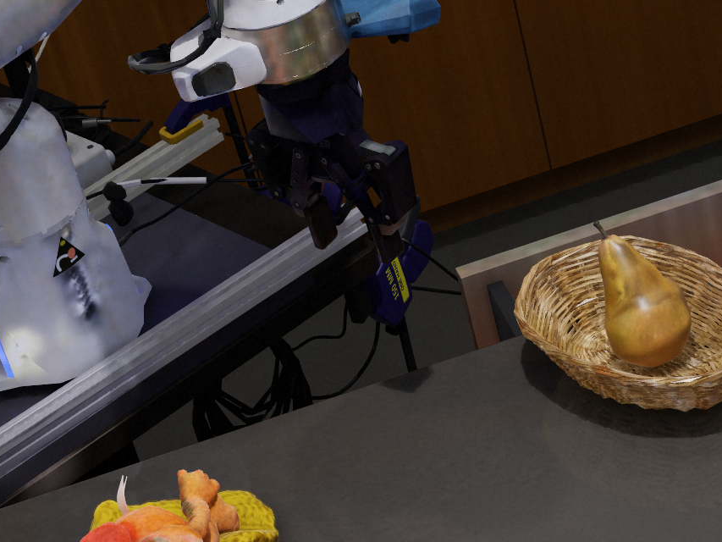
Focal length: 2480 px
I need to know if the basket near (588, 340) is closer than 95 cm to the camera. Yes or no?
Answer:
no
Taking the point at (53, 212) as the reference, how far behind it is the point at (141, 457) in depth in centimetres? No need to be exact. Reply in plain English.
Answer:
The gap is 144 cm.
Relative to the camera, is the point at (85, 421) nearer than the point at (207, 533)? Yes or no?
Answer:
no
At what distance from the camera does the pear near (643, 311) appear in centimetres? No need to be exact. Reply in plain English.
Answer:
Close to 187 cm.
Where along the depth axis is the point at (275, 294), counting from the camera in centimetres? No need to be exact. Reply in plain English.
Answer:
The camera is 228 cm from the point at (275, 294).
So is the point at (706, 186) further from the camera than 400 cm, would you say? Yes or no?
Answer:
no
